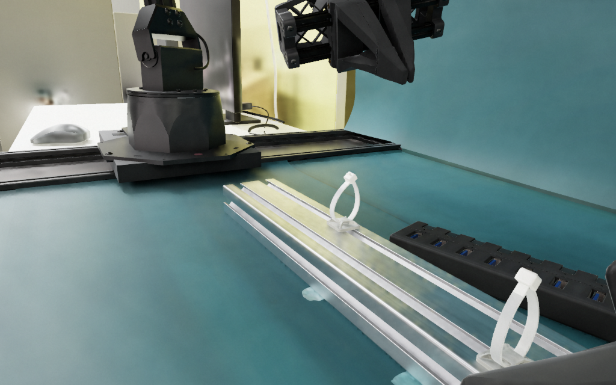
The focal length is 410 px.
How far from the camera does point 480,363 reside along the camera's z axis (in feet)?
0.584

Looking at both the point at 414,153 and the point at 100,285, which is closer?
the point at 100,285

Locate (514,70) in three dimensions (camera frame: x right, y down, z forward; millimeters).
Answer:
(283, -167, 558)

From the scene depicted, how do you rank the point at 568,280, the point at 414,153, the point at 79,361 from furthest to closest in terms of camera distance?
the point at 414,153, the point at 568,280, the point at 79,361

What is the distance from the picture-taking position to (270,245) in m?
0.340

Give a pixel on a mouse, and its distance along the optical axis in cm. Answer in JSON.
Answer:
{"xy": [56, 135], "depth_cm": 84.2}

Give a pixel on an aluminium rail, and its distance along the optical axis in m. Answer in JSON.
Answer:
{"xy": [384, 276], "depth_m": 0.250}

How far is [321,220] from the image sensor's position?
335 mm

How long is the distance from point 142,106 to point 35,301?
312mm

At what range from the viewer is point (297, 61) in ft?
1.175

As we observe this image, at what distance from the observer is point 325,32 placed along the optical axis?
39.0 cm

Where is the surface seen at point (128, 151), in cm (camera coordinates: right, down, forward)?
(-23.5, -5.4, 53.4)

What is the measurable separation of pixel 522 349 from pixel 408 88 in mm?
619

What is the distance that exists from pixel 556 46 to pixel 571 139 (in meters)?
0.118

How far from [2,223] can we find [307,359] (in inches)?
13.46

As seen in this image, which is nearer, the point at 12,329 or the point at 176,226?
the point at 12,329

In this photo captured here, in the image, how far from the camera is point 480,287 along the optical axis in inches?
11.32

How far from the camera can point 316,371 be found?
0.698 feet

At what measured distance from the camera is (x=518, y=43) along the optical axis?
0.549 m
